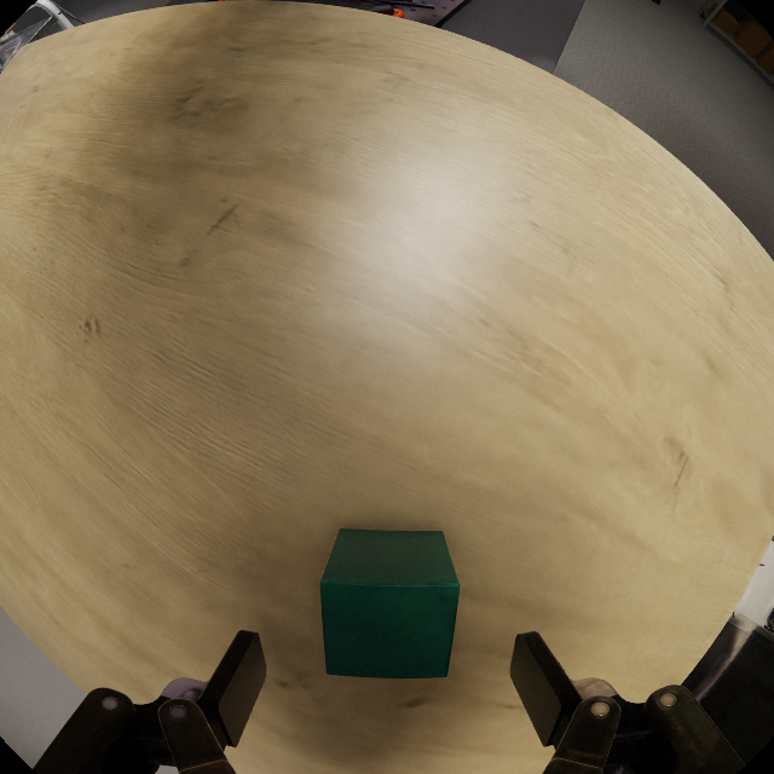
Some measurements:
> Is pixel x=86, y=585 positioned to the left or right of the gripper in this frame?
Left
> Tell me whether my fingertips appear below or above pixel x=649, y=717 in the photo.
Above
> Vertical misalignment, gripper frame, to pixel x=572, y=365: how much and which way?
10.1 centimeters up
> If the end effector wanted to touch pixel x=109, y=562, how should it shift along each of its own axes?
18.2 centimeters to the left, 2.4 centimeters down, 5.8 centimeters forward
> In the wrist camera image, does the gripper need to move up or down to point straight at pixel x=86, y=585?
Down
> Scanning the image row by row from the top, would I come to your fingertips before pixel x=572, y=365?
No
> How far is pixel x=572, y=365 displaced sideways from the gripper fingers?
9.1 centimeters to the right
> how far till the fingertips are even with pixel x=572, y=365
5.3 centimeters
